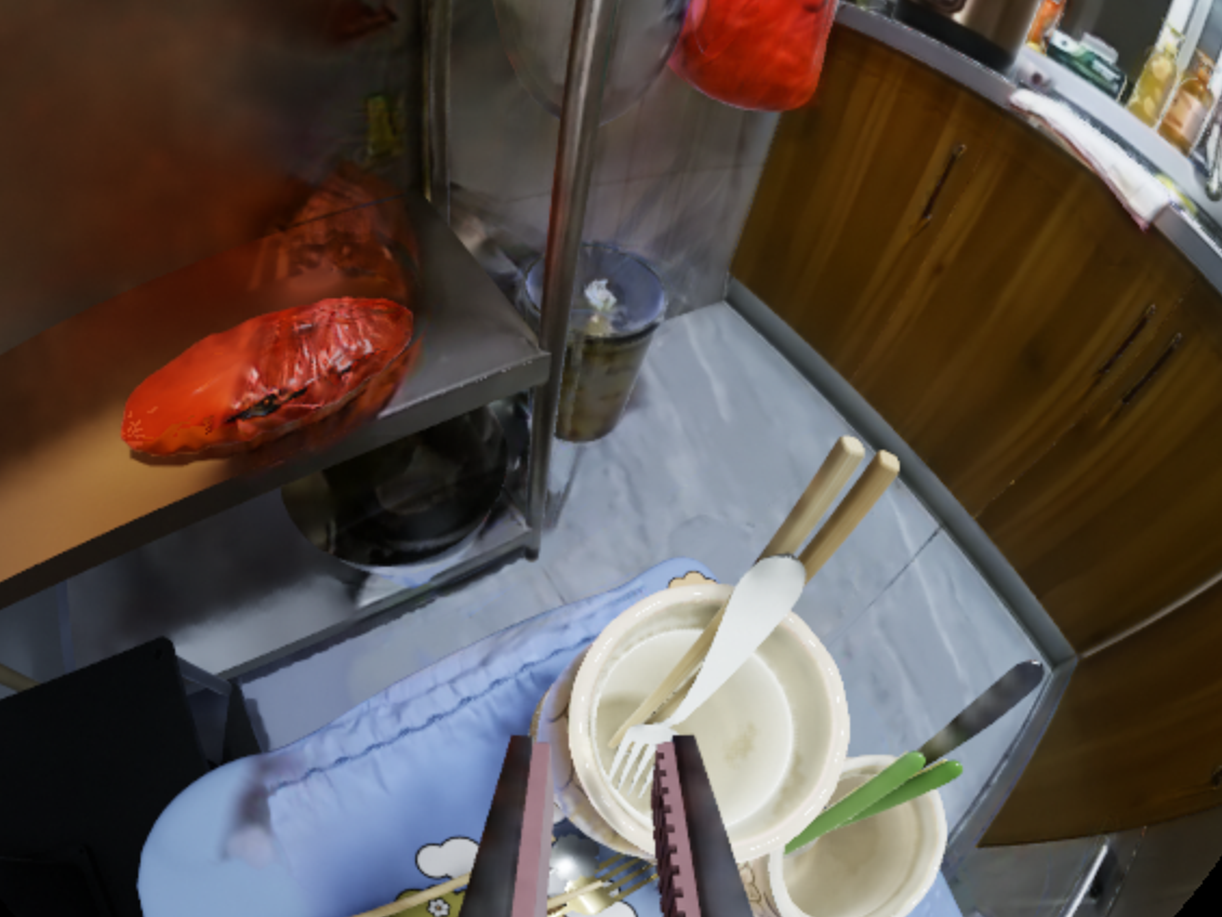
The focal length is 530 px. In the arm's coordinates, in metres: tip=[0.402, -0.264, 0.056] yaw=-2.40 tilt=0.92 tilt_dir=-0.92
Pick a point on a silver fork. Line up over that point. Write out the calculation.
Silver fork: pixel (729, 652)
Spot straight below the gripper: (569, 781)
Offset right in the image ~ 0.047 m
Offset up in the image ~ 0.038 m
Image right, in the arm's axes = (cos(yaw), sin(yaw)) = (cos(-2.40), sin(-2.40)) = (-0.737, -0.675)
Image up, in the arm's axes = (-sin(yaw), cos(yaw)) = (0.675, -0.737)
Move = offset right * image right + offset up * image up = 0.047 * (-0.737, -0.675) + 0.038 * (0.675, -0.737) = (-0.009, -0.060) m
Target = tip + move = (0.402, -0.264) + (-0.009, -0.060) = (0.393, -0.324) m
Distance to move = sqrt((-0.009)**2 + (-0.060)**2) = 0.061 m
Lined up before moving (within 0.02 m)? 0.061 >= 0.02, so no
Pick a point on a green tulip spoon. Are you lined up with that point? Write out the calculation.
Green tulip spoon: pixel (877, 790)
Spot straight below the gripper: (569, 781)
Offset right in the image ~ 0.113 m
Offset up in the image ~ -0.016 m
Image right, in the arm's axes = (cos(yaw), sin(yaw)) = (cos(-2.40), sin(-2.40)) = (-0.737, -0.675)
Image up, in the arm's axes = (-sin(yaw), cos(yaw)) = (0.675, -0.737)
Move = offset right * image right + offset up * image up = 0.113 * (-0.737, -0.675) + (-0.016) * (0.675, -0.737) = (-0.094, -0.064) m
Target = tip + move = (0.402, -0.264) + (-0.094, -0.064) = (0.308, -0.328) m
Distance to move = sqrt((-0.094)**2 + (-0.064)**2) = 0.114 m
Lined up (within 0.02 m)? 0.114 >= 0.02, so no
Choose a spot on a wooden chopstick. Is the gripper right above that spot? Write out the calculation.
Wooden chopstick: pixel (427, 896)
Spot straight below the gripper: (569, 781)
Offset right in the image ~ -0.062 m
Offset up in the image ~ -0.073 m
Image right, in the arm's axes = (cos(yaw), sin(yaw)) = (cos(-2.40), sin(-2.40)) = (-0.737, -0.675)
Image up, in the arm's axes = (-sin(yaw), cos(yaw)) = (0.675, -0.737)
Move = offset right * image right + offset up * image up = -0.062 * (-0.737, -0.675) + (-0.073) * (0.675, -0.737) = (-0.004, 0.096) m
Target = tip + move = (0.402, -0.264) + (-0.004, 0.096) = (0.398, -0.168) m
Distance to move = sqrt((-0.004)**2 + 0.096**2) = 0.096 m
Lined up (within 0.02 m)? 0.096 >= 0.02, so no
